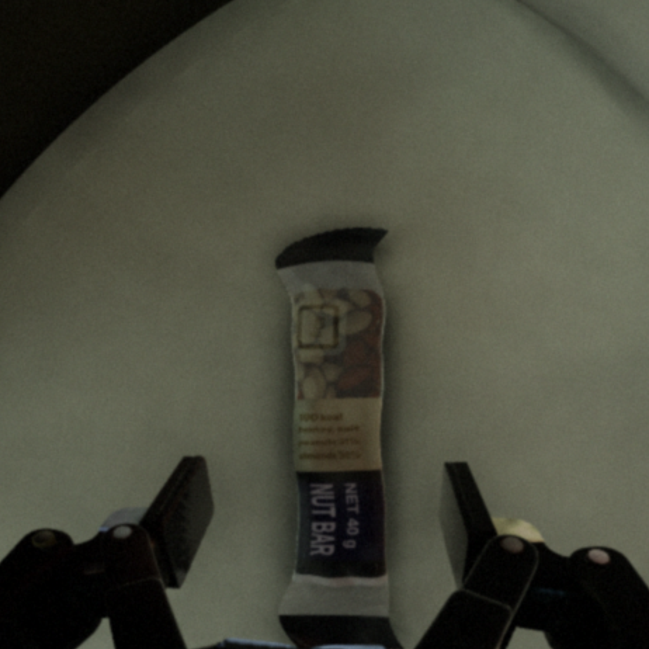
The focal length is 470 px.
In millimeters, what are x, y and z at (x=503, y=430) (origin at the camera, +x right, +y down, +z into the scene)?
(71, 42, 172)

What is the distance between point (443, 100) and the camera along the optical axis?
207 millimetres

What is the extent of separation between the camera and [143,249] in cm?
20.2

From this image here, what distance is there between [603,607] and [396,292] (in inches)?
5.55

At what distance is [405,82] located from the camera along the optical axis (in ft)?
0.69

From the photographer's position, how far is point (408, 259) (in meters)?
0.19

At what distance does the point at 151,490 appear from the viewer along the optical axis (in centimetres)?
17.8

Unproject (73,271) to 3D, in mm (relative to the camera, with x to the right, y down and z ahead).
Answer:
(-121, -27, 203)

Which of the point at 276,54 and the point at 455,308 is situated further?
the point at 276,54

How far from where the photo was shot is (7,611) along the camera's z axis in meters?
0.06

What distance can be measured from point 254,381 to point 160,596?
0.12 m

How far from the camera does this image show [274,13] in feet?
0.75

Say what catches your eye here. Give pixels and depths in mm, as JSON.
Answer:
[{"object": "wrapped snack", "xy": [330, 479], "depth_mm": 154}]

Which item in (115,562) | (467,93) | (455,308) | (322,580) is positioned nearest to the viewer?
(115,562)

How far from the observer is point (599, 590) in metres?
0.07

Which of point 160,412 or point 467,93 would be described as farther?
point 467,93

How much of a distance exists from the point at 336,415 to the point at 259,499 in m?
0.05

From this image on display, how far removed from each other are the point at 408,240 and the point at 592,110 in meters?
0.13
